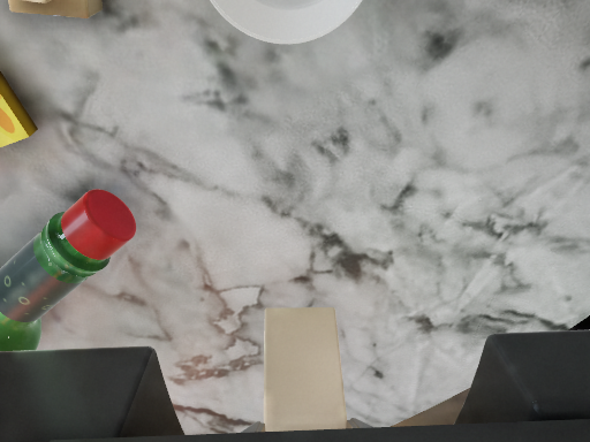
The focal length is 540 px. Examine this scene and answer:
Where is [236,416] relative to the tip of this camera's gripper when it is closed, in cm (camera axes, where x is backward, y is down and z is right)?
(-14.0, 4.6, -3.4)

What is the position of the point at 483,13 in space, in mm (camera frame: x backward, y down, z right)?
(-183, -71, 65)

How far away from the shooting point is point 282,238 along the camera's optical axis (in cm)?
23.3

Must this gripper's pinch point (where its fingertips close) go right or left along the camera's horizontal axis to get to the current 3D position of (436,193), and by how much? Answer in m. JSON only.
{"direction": "right", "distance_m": 0.056}

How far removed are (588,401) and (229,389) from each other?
0.848 ft

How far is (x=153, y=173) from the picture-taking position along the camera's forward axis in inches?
8.53

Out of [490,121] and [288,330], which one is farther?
[490,121]

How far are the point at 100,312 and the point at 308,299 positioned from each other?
0.327 ft

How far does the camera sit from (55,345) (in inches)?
10.55

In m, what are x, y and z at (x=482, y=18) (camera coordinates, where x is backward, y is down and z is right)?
(-0.184, -0.070, 0.065)

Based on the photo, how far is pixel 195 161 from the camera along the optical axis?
8.42 inches

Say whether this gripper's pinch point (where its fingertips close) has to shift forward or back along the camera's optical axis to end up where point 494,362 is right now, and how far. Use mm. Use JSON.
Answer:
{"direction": "back", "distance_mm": 105}

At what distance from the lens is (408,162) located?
0.213 meters

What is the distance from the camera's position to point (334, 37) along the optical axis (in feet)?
0.617

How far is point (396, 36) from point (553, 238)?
114 millimetres

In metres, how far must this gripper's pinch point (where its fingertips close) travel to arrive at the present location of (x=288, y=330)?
0.036

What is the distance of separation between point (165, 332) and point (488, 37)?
0.192 metres

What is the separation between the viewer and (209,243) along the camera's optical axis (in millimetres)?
235

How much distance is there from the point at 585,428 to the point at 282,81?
0.566ft

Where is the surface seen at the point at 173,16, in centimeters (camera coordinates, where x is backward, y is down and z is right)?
(-18.5, -7.1, -4.2)

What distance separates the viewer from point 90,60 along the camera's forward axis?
0.193 m

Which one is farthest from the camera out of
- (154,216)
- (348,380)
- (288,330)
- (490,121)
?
(348,380)

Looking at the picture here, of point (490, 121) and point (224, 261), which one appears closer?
point (490, 121)

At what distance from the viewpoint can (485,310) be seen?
0.253 meters

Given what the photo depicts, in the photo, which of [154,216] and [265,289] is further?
[265,289]

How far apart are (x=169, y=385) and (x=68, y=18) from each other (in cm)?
18.4

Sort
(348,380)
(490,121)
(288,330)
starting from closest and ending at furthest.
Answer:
(288,330) < (490,121) < (348,380)
